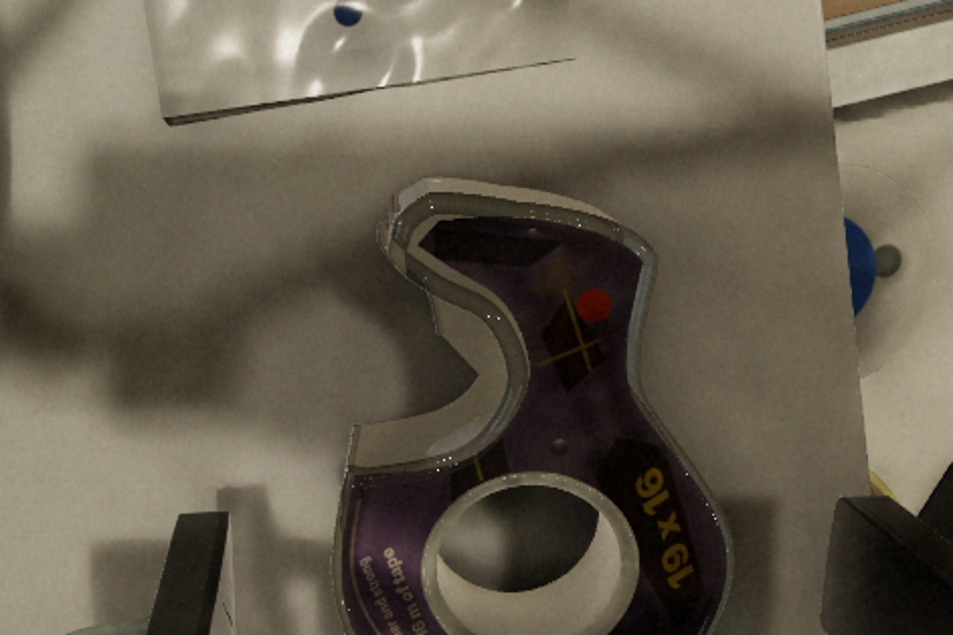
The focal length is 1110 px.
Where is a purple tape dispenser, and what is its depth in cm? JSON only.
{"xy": [571, 381], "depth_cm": 14.5}
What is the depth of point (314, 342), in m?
0.170
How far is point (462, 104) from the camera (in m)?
0.159
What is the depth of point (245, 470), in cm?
17.6
